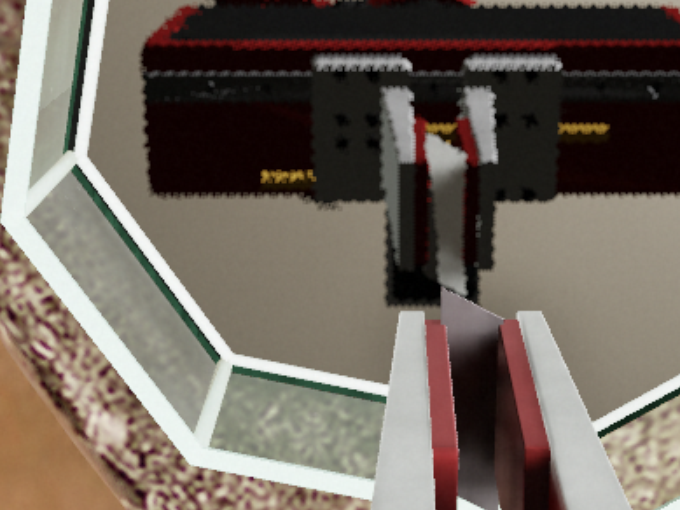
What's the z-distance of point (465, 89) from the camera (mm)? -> Approximately 213 millimeters.
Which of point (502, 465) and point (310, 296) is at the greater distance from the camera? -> point (310, 296)
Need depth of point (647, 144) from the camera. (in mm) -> 215 millimeters, roughly.
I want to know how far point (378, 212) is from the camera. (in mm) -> Approximately 221 millimeters.
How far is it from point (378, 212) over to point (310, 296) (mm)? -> Best guess: 20 millimeters.
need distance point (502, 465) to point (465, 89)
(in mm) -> I'd say 72 millimeters.
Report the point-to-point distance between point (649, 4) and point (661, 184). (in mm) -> Looks like 31 millimeters.
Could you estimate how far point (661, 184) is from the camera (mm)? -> It's about 217 millimeters away.
